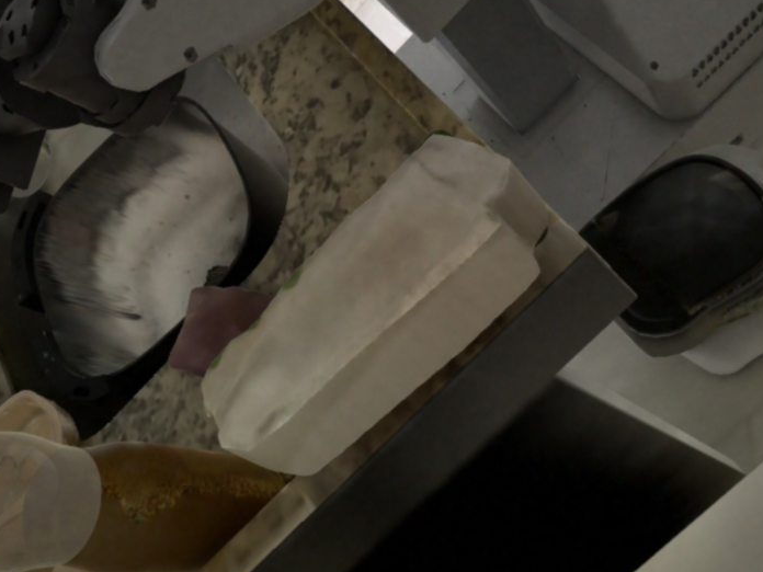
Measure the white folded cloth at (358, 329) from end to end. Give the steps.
Physical size ≈ 17.7 cm
Edges: (233, 453), (519, 172)
Apparent size = √((519 − 233)² + (453 − 172)²) = 401 px
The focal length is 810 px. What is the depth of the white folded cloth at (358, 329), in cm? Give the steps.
Depth = focal length × physical size ÷ apparent size = 810 × 17.7 ÷ 401 = 35.8 cm
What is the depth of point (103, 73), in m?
0.364
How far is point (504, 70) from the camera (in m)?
1.109
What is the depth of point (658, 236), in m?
0.906
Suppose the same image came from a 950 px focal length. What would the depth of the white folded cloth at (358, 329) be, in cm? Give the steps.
Depth = focal length × physical size ÷ apparent size = 950 × 17.7 ÷ 401 = 41.9 cm
